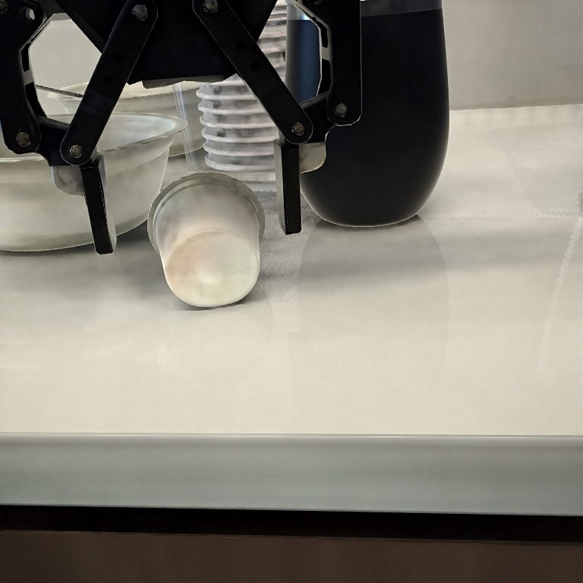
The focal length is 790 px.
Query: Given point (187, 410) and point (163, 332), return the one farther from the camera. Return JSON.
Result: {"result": "point (163, 332)"}
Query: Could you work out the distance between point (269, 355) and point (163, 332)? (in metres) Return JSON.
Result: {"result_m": 0.050}
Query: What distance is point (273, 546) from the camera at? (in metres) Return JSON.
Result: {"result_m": 0.260}
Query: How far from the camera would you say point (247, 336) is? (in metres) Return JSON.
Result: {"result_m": 0.300}
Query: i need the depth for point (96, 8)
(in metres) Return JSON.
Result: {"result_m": 0.287}
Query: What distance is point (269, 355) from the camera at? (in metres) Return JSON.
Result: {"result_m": 0.283}
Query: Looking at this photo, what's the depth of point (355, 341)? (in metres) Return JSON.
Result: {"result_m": 0.289}
